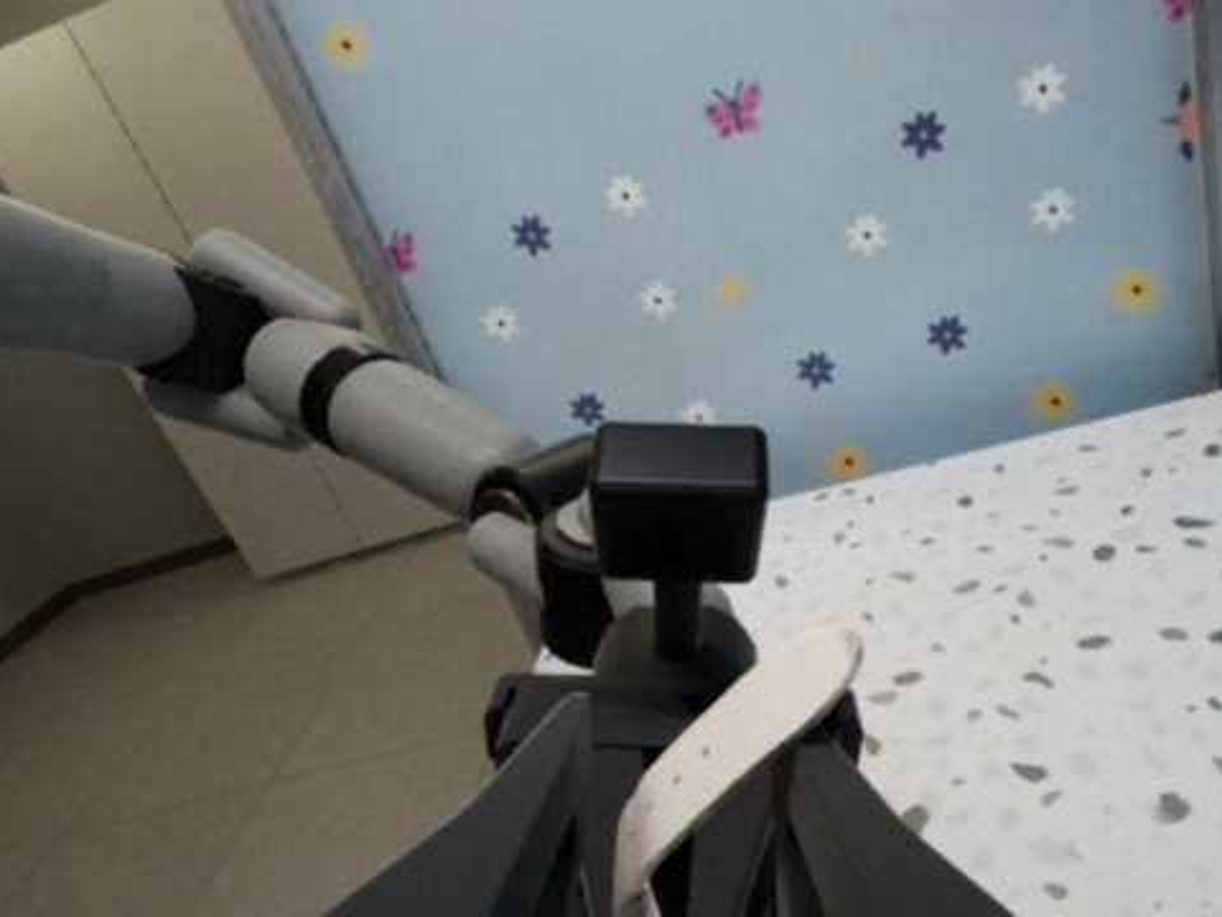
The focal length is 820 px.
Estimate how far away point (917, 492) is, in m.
0.746
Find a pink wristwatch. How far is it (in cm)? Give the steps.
Position in the image: (793, 678)
Edges: (613, 892), (832, 626)
Span in pixels = sqrt((832 - 613)**2 + (892 - 626)**2) = 345 px
Actual span ~ 4.5 cm
Distance from the camera = focal length * actual span / span in pixels = 820 * 4.5 / 345 = 10.7 cm
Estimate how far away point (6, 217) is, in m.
0.360
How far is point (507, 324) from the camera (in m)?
0.836
